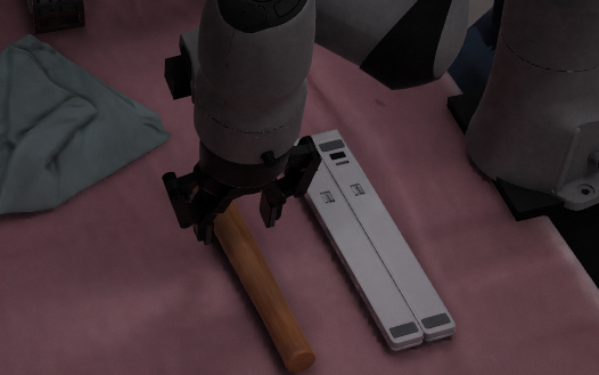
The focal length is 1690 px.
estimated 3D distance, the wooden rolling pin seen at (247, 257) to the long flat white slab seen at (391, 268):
0.13 m
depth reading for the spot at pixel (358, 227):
1.55 m
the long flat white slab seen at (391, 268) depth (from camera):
1.52 m
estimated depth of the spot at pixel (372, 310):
1.48 m
